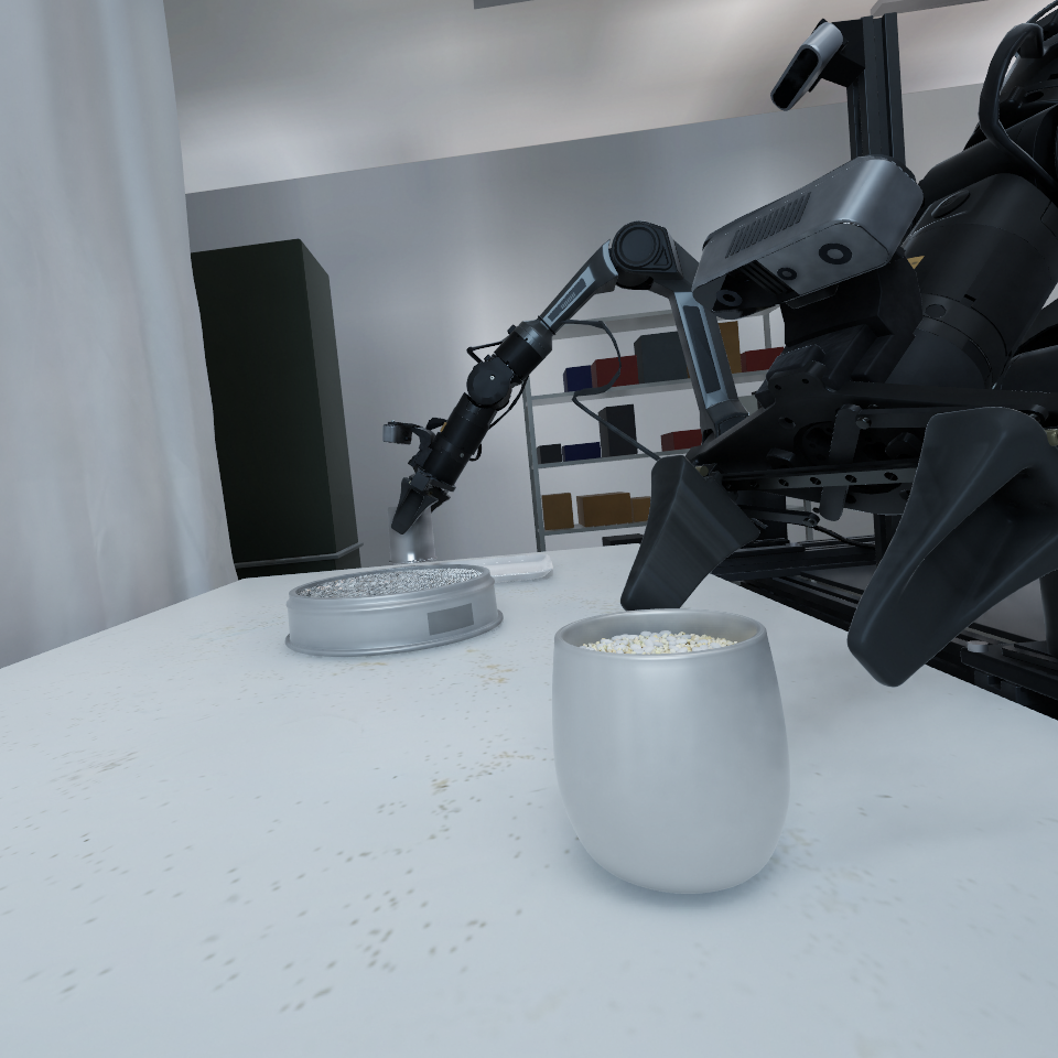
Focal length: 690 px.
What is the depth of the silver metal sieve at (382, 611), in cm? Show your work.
Physical size: about 18.6 cm
Endpoints: (289, 623), (495, 598)
Size in the image = sqrt((495 - 289)^2 + (623 - 598)^2) = 208 px
Distance from the camera = focal length * physical size / size in the image = 690 * 18.6 / 208 = 61.7 cm
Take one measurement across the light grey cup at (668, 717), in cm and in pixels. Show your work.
Physical size: about 9.6 cm
Endpoints: (662, 608), (680, 893)
Size in the image = sqrt((680 - 662)^2 + (893 - 608)^2) = 286 px
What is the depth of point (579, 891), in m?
0.220
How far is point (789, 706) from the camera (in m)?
0.359
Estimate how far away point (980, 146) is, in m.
0.288
